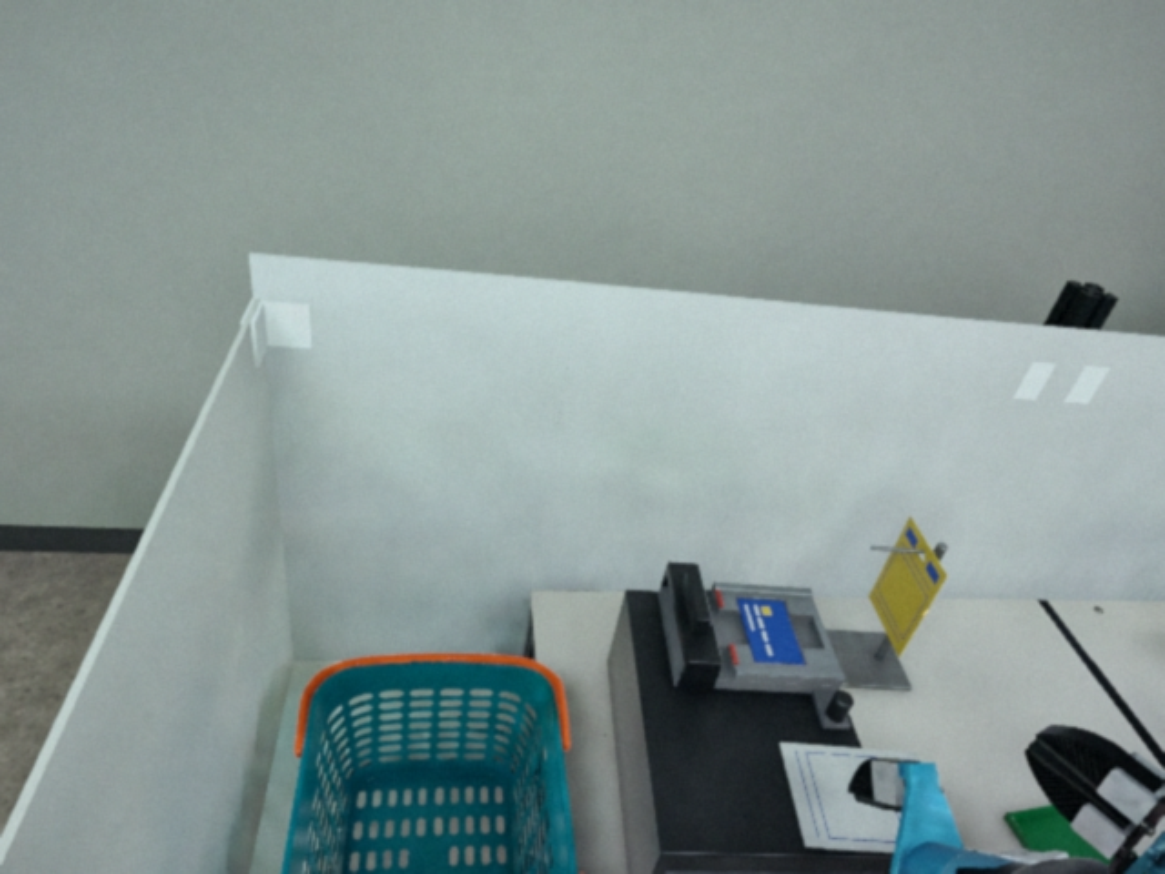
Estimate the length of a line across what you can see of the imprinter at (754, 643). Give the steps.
True size ≈ 18.7 cm
Edge pixels: (662, 624), (838, 662)
Size in the image = √((838 - 662)² + (662 - 624)²) = 180 px
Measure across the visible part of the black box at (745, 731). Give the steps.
True size ≈ 25.0 cm
Edge pixels: (613, 731), (857, 731)
Size in the image = 857 - 613 = 244 px
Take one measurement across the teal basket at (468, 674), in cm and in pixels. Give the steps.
True size ≈ 25.5 cm
Edge pixels: (300, 763), (563, 763)
Size in the image = 563 - 300 = 263 px
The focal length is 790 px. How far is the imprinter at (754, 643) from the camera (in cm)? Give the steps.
Distance = focal length · true size / size in the image = 790 · 18.7 / 180 = 82.1 cm
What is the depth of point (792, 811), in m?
0.705
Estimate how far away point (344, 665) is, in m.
0.855
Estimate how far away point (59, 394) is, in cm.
173.4
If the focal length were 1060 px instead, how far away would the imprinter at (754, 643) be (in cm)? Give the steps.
Distance = focal length · true size / size in the image = 1060 · 18.7 / 180 = 110.1 cm
